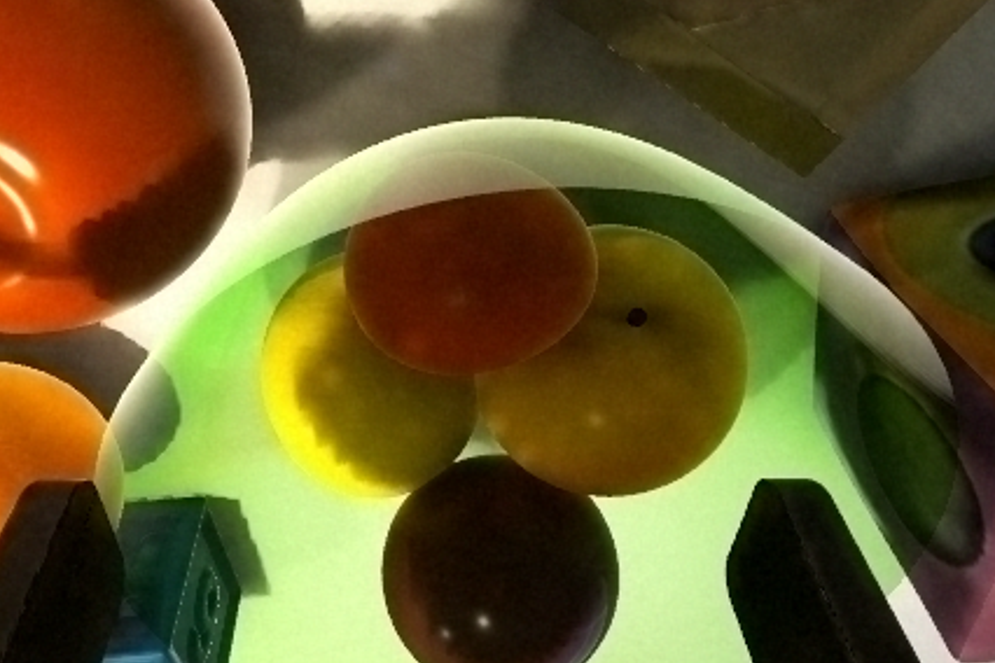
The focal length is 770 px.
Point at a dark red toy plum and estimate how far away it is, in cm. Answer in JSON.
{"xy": [496, 575], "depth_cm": 15.7}
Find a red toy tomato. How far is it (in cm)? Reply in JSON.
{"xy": [12, 136], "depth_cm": 11.1}
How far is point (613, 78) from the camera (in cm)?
18.0
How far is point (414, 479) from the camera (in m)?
0.174
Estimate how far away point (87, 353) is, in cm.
22.5
